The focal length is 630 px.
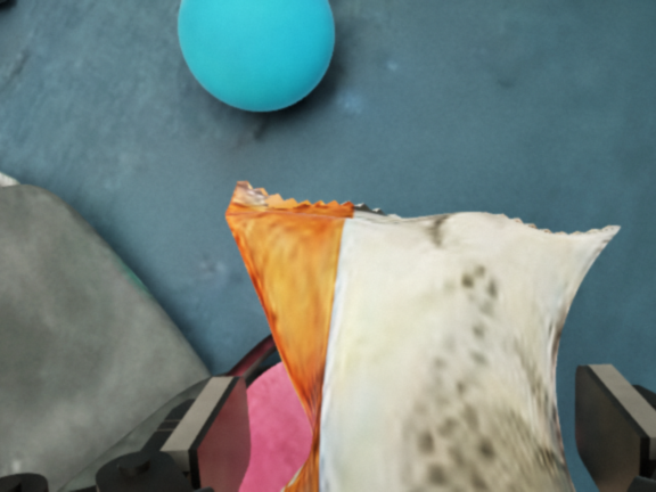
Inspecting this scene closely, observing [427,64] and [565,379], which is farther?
[427,64]

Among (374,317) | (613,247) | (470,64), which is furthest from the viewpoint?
(470,64)

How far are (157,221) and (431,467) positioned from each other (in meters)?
0.192

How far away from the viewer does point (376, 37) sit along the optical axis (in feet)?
0.935

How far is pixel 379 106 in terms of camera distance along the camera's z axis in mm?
278

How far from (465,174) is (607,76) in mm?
78

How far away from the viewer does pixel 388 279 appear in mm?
133

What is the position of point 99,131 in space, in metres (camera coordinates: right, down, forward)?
(-0.103, -0.052, 0.289)

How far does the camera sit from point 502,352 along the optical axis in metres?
0.128

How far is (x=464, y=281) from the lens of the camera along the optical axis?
5.14 inches

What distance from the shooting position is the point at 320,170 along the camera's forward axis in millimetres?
276

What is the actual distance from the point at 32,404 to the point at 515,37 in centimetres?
25.2

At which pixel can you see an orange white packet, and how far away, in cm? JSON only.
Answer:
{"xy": [380, 317], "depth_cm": 12.8}

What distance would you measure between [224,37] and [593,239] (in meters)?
0.154

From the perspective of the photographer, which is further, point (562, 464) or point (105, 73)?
point (105, 73)

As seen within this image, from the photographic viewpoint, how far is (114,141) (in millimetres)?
288

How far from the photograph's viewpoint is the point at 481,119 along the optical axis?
10.74 inches

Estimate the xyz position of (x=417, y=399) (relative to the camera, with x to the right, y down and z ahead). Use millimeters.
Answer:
(18, 30, 122)
